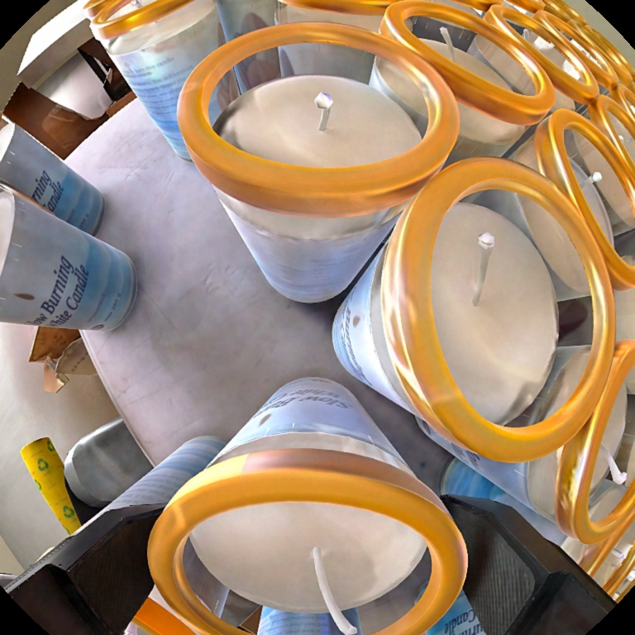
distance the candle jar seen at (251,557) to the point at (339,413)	2 inches
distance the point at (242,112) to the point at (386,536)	5 inches
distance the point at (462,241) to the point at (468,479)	6 inches
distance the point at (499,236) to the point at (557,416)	2 inches
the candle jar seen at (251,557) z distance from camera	2 inches
